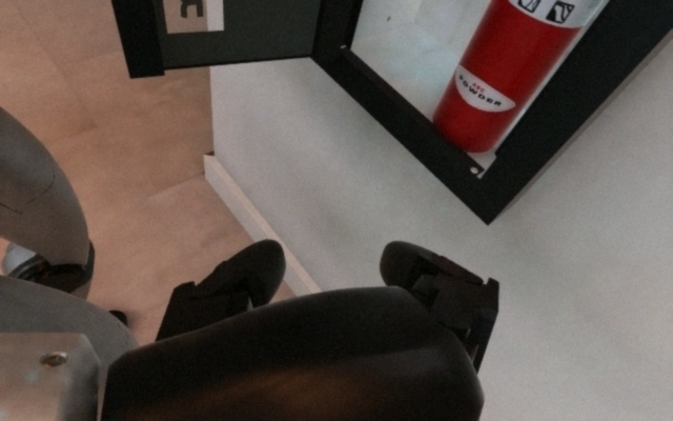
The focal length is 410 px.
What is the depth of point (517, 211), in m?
0.44
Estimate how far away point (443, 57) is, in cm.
51.7
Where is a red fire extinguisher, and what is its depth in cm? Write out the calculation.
Position in the image: (485, 109)
Edge pixels: (474, 32), (542, 82)
Size in pixels = √((542 − 474)² + (82 − 32)²) = 84 px
Physical size ≈ 7.4 cm
Distance = focal length × physical size / size in pixels = 410 × 7.4 / 84 = 36.1 cm
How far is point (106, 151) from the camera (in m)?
1.16
